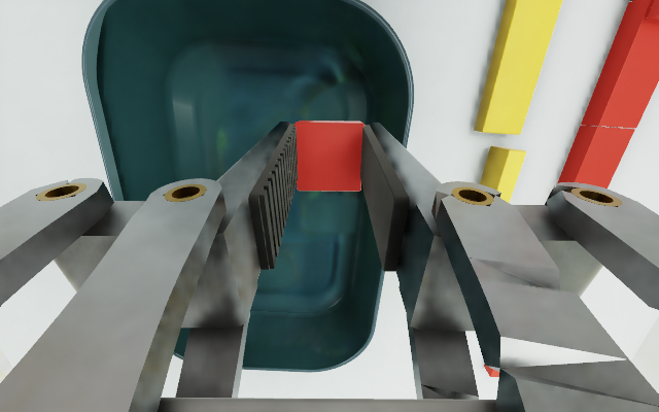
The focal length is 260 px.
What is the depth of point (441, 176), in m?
0.202
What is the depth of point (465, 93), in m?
0.181
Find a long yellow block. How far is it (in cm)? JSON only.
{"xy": [524, 44], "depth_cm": 15.9}
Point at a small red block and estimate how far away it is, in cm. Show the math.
Location: (326, 167)
Opposite edges: (327, 190), (329, 121)
Apparent span = sqrt((329 - 327)**2 + (190 - 121)**2) = 69 px
True span ~ 2.8 cm
Distance from the camera = focal length * true span / apparent span = 260 * 2.8 / 69 = 10.6 cm
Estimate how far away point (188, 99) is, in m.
0.178
